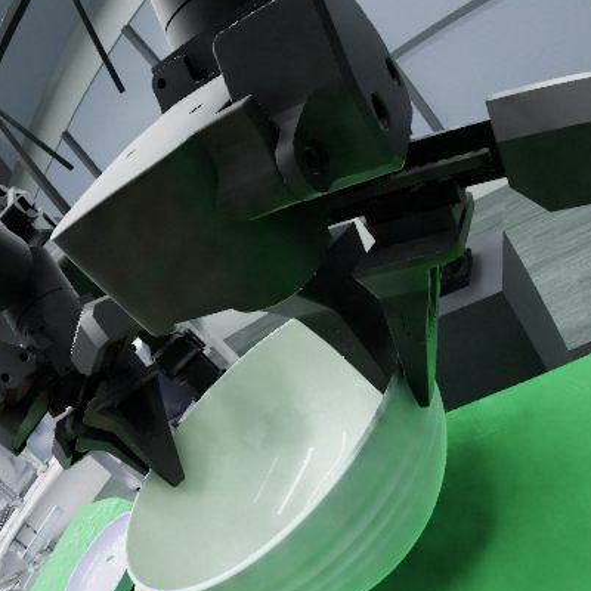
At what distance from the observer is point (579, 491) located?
18.2 cm

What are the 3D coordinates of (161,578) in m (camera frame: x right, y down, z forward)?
(-0.073, 0.141, 0.187)

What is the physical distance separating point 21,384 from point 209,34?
0.21 metres

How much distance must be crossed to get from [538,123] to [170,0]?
0.10 m

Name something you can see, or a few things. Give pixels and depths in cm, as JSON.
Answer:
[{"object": "large bowl", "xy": [340, 461], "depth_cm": 28.6}]

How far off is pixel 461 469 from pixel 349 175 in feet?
0.84

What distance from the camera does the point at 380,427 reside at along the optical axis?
14.1cm

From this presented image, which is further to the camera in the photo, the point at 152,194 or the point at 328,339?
the point at 328,339

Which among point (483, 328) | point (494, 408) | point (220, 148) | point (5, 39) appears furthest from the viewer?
point (5, 39)

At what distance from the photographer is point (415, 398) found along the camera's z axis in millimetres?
157

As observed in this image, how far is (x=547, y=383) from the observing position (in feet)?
0.86

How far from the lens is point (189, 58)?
107 mm

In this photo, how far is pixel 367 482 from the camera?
0.14 metres

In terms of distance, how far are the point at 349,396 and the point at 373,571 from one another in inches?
6.08

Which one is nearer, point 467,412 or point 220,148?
point 220,148

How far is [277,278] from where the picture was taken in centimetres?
7.1

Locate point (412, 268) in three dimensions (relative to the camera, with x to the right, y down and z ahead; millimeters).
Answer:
(30, -7, 111)

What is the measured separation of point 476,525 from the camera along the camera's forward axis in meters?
0.21
